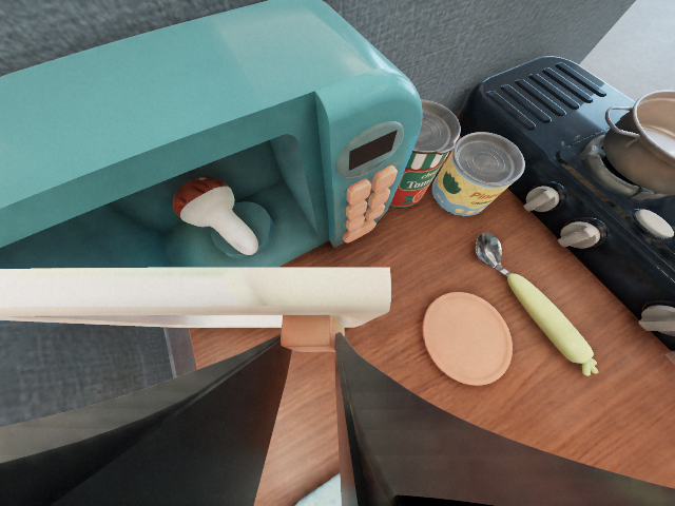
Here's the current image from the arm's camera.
d(the orange plate at <451, 337>, the small spoon at <533, 304>) = 3 inches.
depth reading for the orange plate at <451, 337> = 8 inches.
pixel <218, 45> ↔ pixel <430, 79> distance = 9 inches.
